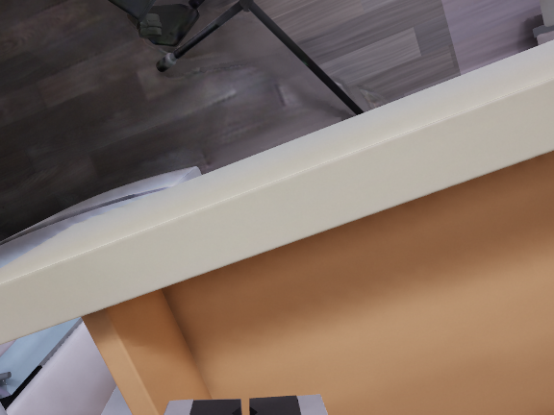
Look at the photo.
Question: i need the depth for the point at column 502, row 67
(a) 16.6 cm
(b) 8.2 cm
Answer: a

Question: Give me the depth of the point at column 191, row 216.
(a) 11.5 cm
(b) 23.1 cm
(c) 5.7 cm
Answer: a

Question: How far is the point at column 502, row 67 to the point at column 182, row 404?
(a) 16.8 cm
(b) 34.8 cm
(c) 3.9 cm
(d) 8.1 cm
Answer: a

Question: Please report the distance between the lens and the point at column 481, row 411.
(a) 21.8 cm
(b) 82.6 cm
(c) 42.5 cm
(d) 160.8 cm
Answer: a

